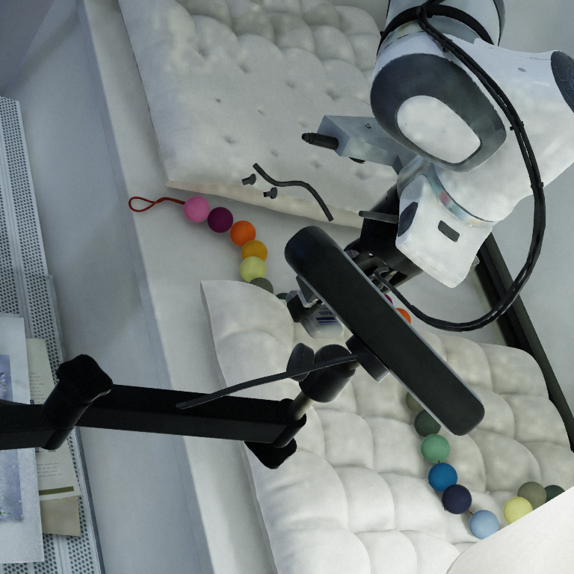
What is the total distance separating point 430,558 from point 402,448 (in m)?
0.12

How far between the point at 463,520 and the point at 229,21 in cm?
72.6

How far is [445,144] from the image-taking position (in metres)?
1.13

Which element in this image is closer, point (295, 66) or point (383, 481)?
point (383, 481)

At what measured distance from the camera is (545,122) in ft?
3.69

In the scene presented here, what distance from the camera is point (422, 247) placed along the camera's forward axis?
3.844 ft

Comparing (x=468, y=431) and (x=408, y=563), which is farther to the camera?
(x=408, y=563)

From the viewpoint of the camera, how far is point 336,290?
0.85 metres

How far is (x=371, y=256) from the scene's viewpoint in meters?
1.26

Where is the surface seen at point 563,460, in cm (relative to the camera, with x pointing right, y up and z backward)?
(29.0, -18.2, -151.4)

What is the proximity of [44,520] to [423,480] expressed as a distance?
0.38 metres

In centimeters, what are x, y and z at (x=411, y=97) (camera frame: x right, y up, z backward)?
(9.6, 14.7, -111.6)

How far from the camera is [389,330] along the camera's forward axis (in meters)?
0.87

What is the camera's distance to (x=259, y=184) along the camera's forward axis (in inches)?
62.67

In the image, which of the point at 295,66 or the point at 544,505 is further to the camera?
the point at 295,66

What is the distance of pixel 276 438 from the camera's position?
0.94 meters

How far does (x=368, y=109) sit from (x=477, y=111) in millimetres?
695

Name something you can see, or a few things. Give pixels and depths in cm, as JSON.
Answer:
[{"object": "colourful ball garland", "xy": [425, 426], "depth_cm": 142.8}]
